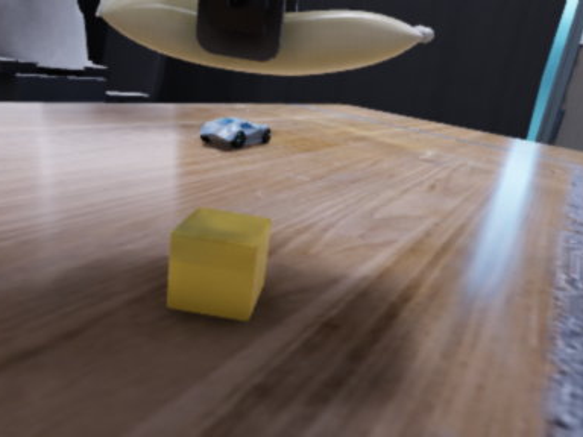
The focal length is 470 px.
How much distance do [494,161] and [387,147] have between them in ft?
0.417

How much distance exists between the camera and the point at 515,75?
1797 millimetres

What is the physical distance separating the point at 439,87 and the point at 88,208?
196.7 centimetres

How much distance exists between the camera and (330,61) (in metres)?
0.136

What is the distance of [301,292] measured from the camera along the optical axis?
162mm

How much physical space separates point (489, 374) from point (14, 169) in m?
0.244

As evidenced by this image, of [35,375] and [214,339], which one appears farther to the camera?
[214,339]

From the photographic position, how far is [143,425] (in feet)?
0.322

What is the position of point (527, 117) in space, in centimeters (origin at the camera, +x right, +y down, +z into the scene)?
(94.3, -40.3, 180.6)

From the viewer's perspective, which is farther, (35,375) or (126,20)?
(126,20)

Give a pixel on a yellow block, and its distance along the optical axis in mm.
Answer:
[228,267], 135 mm

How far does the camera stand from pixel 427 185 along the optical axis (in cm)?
34.9

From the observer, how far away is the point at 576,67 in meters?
1.708

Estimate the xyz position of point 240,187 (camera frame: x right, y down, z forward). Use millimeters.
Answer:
(-29, -18, 276)

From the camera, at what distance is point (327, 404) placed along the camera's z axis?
0.110 meters

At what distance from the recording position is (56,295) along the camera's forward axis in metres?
0.142

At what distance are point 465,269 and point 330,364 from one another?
10.2cm

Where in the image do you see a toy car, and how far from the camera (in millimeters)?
(223,134), 369 millimeters

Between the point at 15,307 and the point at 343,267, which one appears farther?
the point at 343,267
